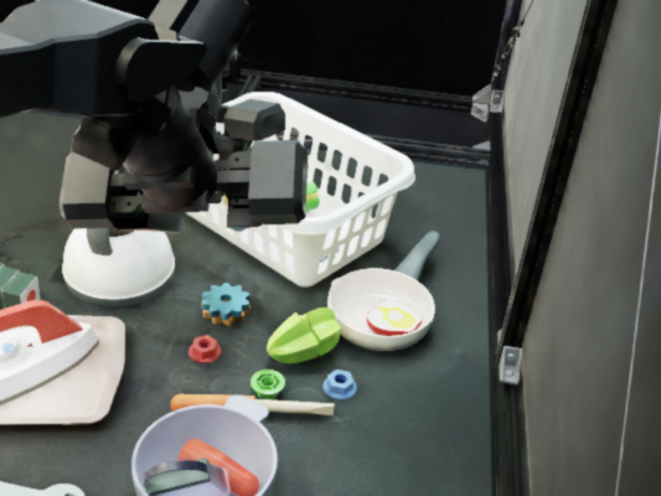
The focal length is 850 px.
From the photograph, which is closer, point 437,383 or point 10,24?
point 10,24

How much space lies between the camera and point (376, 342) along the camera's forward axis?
889mm

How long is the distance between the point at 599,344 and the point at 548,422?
0.473ft

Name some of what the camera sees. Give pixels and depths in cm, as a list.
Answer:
- white toy iron (16, 360): 81.7 cm
- white basket (303, 264): 95.3 cm
- blue nut (346, 387): 84.6 cm

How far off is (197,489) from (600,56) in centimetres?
47.3

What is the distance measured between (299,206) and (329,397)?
28.9 cm

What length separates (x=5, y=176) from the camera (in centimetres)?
112.8

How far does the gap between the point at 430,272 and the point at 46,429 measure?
0.47m

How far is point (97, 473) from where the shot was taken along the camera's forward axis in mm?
755

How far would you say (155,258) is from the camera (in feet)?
3.08

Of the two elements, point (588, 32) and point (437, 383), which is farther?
point (437, 383)

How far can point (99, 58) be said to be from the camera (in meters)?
0.46

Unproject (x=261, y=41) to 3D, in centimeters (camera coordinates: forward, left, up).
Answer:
(143.2, 11.6, 34.6)

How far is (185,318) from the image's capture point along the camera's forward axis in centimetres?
92.9

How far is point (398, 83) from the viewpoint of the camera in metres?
1.39

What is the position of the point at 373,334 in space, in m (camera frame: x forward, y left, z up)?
(0.927, -0.047, -0.093)

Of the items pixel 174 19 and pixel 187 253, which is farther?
pixel 187 253

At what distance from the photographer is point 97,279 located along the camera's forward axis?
917 millimetres
